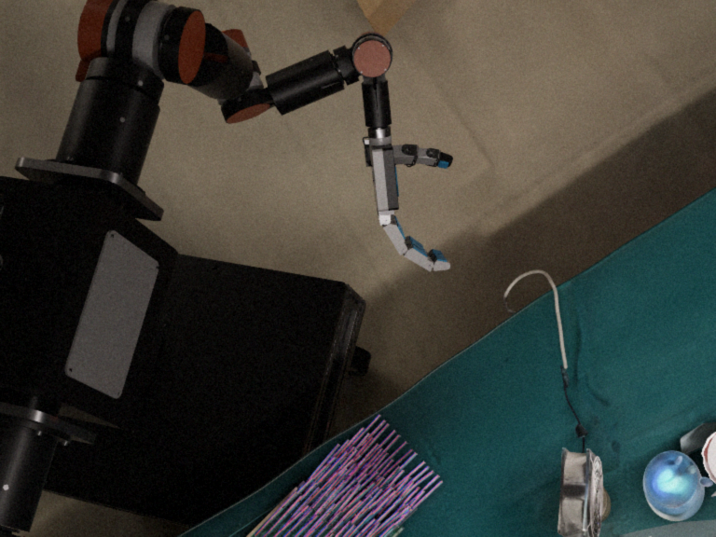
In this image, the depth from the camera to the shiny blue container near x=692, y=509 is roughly 195 cm.
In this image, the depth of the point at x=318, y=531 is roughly 213 cm.
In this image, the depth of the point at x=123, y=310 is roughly 212 cm.
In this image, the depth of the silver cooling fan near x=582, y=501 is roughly 190 cm.
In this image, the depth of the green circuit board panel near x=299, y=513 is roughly 213 cm.
